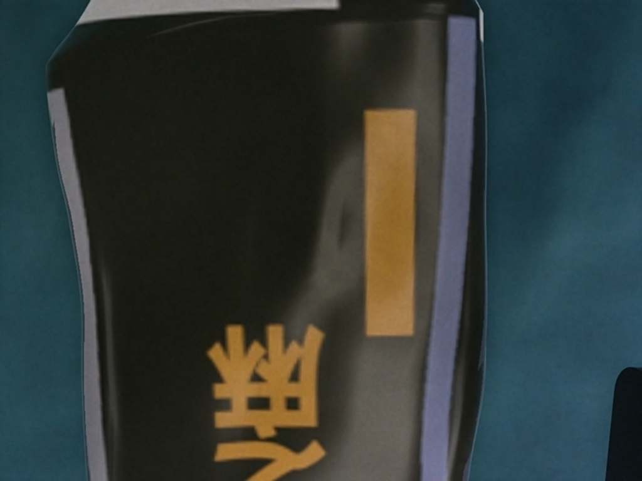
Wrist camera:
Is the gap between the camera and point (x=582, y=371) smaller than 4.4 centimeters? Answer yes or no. No.
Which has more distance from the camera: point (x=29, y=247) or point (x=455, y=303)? Point (x=29, y=247).
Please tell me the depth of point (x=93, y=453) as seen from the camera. ~7.3 centimeters.
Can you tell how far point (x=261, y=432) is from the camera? ~7.0 centimeters.
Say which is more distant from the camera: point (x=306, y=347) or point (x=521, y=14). Point (x=521, y=14).
